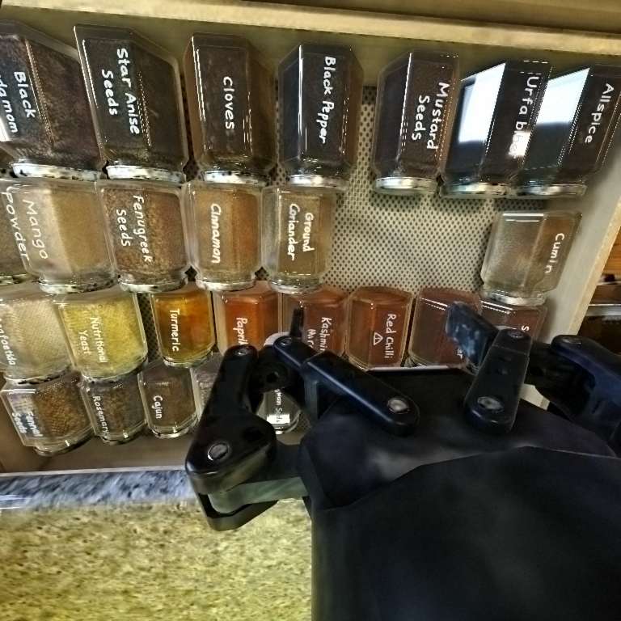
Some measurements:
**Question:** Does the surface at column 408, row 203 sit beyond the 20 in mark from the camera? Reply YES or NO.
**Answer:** NO

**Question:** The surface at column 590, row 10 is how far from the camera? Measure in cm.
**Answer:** 18.0

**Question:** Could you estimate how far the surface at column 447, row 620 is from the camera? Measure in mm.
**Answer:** 28

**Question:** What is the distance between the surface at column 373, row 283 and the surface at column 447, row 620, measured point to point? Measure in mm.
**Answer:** 320

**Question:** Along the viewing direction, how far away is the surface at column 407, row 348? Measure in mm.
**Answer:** 370

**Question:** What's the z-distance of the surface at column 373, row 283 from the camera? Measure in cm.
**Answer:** 33.3

